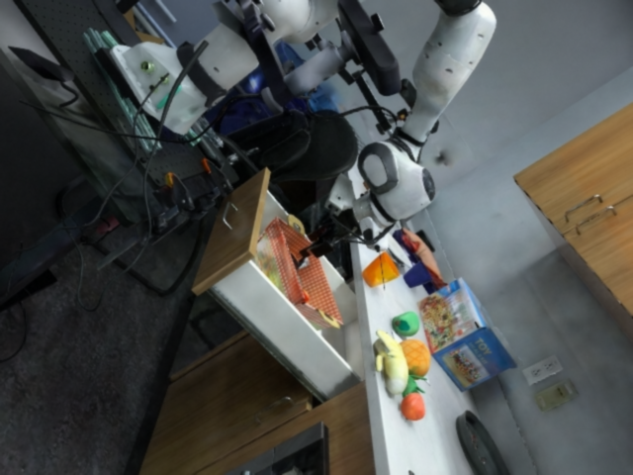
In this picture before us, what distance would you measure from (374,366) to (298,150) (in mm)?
1083

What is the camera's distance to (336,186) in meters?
1.241

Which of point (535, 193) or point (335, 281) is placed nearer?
point (335, 281)

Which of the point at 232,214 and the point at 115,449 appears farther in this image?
the point at 115,449

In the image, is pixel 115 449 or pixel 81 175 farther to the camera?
pixel 81 175

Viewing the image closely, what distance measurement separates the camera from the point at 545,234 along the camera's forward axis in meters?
2.208

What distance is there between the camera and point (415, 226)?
2.893 m

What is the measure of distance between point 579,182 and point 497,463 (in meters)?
0.854

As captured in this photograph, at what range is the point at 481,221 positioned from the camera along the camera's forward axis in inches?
101.01

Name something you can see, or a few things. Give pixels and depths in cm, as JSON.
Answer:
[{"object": "yellow banana toy", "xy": [386, 360], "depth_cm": 118.5}, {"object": "red toy fruit", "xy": [408, 406], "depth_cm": 113.7}, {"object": "toy food set box", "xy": [454, 308], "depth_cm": 176.2}, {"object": "dark gray pan", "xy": [496, 462], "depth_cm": 154.8}]

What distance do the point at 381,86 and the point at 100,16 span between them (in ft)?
3.024

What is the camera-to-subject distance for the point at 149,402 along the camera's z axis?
1.855 meters

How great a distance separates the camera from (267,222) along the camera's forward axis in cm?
148.8

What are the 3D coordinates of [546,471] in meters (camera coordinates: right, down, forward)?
(0.610, 0.621, 1.477)

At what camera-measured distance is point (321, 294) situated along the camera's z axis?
1414mm

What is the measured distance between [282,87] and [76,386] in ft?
4.196

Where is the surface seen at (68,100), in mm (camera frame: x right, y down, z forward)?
(-447, -247, 1004)

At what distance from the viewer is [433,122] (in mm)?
1231
